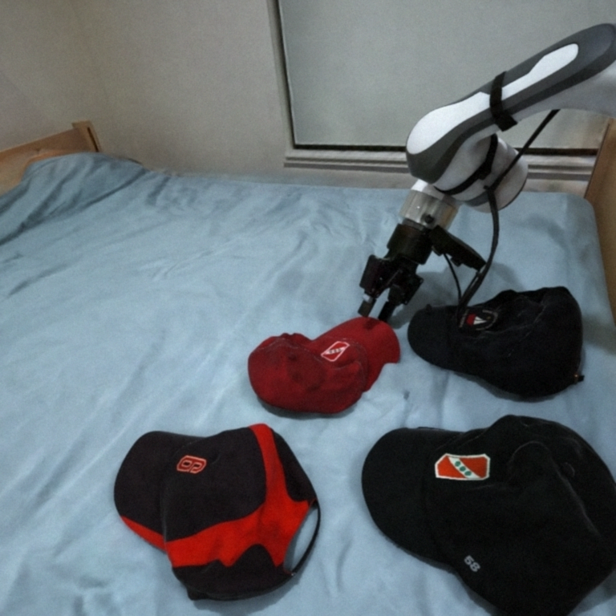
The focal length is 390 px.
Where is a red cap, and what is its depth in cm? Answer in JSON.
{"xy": [335, 365], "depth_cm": 62.6}
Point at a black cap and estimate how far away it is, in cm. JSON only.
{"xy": [549, 330], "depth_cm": 53.8}
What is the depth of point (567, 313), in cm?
55.1
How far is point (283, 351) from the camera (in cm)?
61.7
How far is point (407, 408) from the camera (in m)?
0.590
